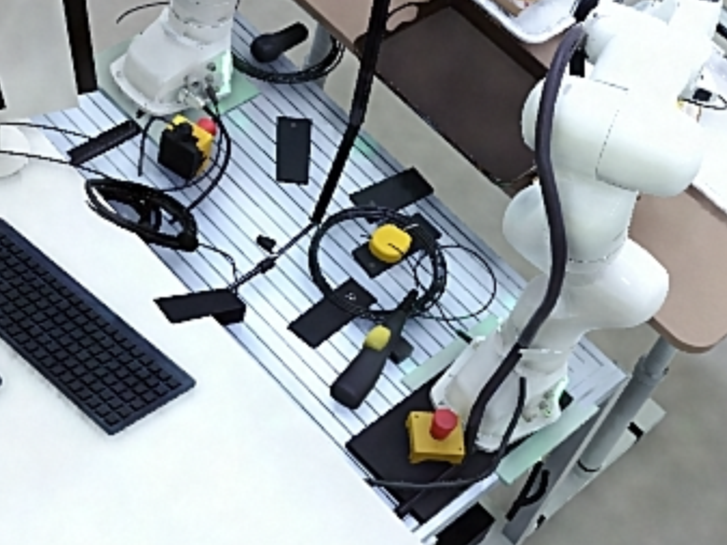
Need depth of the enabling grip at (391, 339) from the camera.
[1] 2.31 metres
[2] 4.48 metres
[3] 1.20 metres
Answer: 1
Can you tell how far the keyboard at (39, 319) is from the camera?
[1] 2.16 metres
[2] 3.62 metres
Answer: 1
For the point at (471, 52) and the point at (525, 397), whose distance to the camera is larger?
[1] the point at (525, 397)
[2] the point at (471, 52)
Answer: 2
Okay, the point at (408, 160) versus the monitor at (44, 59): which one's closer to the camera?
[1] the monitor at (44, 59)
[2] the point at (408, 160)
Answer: 1
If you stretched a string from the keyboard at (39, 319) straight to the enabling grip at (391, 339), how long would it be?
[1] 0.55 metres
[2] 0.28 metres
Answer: 1
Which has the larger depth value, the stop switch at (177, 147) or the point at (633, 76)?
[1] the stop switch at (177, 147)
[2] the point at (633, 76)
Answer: 1
